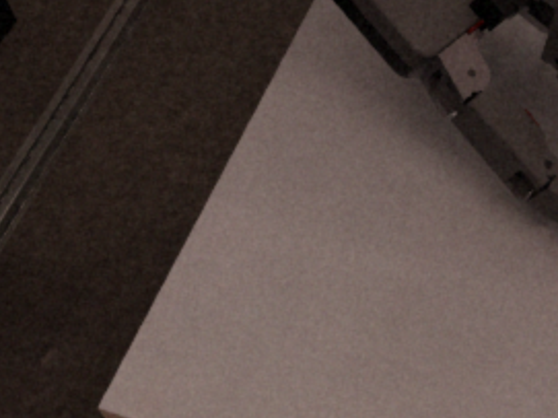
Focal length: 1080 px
Input: Depth check: which is nearer the camera, pixel x=493, y=353 or pixel x=534, y=110?
Output: pixel x=493, y=353
Input: Does pixel x=46, y=219 or pixel x=344, y=5 sit farther from the camera?
Output: pixel x=46, y=219
Input: Tell me the distance from the camera to pixel x=206, y=318.
Output: roughly 739 mm
Input: Kindly provide the distance between pixel x=344, y=5 and pixel x=128, y=293.
Output: roughly 839 mm
Input: Give the depth of pixel x=470, y=112 relative to the camera.
Output: roughly 698 mm
Input: Is pixel x=128, y=293 out past 3000 mm from the camera? (yes/no)
Output: no
Input: Estimate the true distance between pixel x=206, y=318 and pixel x=46, y=219.
Output: roughly 891 mm
